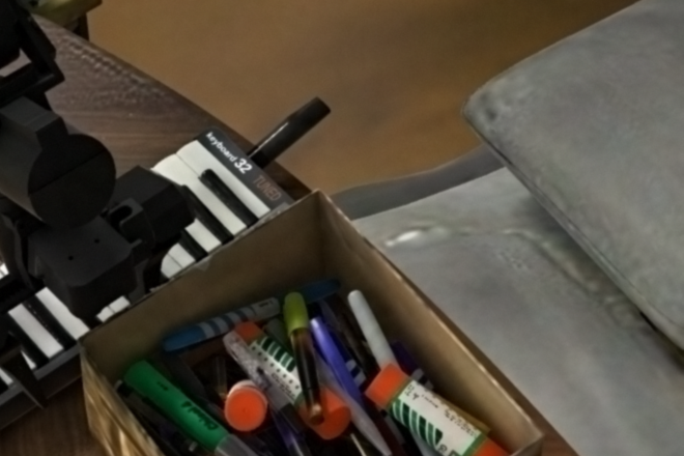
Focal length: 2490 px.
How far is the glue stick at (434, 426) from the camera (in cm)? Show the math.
True span ≈ 2.6 cm
Opposite edges: (424, 440), (449, 408)
Apparent span = sqrt((449 - 424)^2 + (440 - 408)^2) = 41 px
Depth = focal length * true span / apparent span = 2490 * 2.6 / 41 = 157.9 cm
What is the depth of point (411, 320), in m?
1.593
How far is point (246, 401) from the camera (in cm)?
154.5
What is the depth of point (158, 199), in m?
1.579
